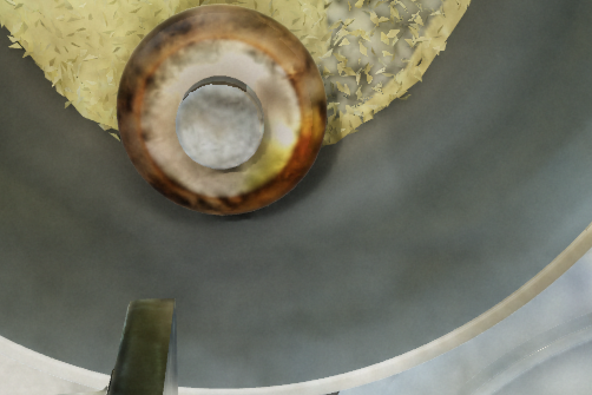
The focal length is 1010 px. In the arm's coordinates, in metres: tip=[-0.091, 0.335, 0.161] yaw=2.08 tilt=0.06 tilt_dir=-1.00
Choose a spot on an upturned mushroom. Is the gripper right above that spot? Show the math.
Upturned mushroom: pixel (225, 73)
Spot straight below the gripper: (350, 117)
Gap right in the image ~ -0.036 m
Gap up in the image ~ 0.017 m
Image right, in the arm's axes = (cos(yaw), sin(yaw)) = (cos(2.08), sin(2.08)) = (-0.487, 0.873)
Image up, in the arm's axes = (-sin(yaw), cos(yaw)) = (-0.873, -0.487)
Move = gap right * image right + gap up * image up = -0.036 * (-0.487, 0.873) + 0.017 * (-0.873, -0.487) = (0.003, -0.040) m
Goal = tip + move = (-0.091, 0.335) + (0.003, -0.040) = (-0.088, 0.295) m
Length of the move = sqrt(0.003**2 + (-0.040)**2) = 0.040 m
Lined up (within 0.02 m)? 0.040 >= 0.02, so no
